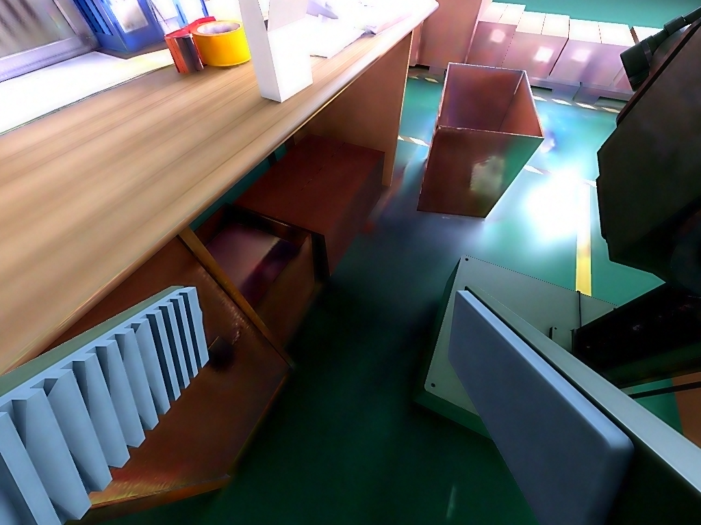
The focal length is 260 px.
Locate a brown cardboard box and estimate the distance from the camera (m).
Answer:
[480,143], 1.024 m

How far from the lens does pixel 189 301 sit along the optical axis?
7.0cm

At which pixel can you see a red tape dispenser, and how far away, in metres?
(223,49), 0.537 metres

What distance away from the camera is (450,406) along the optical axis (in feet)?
2.364

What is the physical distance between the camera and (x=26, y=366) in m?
0.041

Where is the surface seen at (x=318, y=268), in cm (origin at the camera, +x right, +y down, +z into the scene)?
(-14.5, 2.7, 119.3)

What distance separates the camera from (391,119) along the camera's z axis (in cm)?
127.0

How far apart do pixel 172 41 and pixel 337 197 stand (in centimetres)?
67.6

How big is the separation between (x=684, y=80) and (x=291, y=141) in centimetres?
171.0

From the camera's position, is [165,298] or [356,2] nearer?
[165,298]

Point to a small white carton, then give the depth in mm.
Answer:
[289,70], 452 mm

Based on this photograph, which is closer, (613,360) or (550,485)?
(550,485)

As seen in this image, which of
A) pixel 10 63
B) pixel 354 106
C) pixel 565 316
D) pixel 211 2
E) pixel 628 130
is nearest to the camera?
pixel 628 130

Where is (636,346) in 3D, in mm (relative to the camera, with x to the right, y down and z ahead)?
(640, 188, 585)

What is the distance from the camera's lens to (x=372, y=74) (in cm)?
115.6

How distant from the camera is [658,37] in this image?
0.487 metres

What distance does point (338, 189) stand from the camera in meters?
1.124

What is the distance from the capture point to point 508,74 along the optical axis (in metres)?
1.309

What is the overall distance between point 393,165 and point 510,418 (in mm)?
1531

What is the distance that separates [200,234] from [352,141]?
0.936 m
